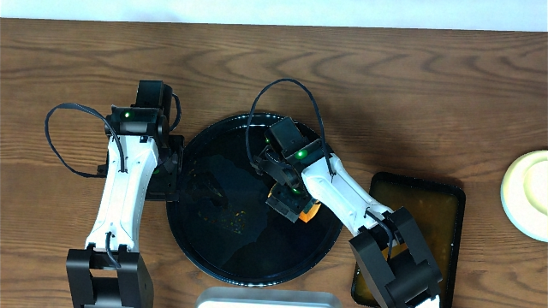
(1) Please tell me the depth of the spot at column 434, row 165 as seen from the camera.
Solution: 1.37 metres.
(2) How far apart, point to point, are the spot at column 246, row 44 and the spot at column 481, row 16?
Solution: 0.51 metres.
(3) What is the true 3D distance from the spot at column 497, row 159 to the spot at column 68, row 172?
Solution: 0.88 metres.
(4) Let me know the depth of the spot at column 481, row 16.
Solution: 1.42 metres.
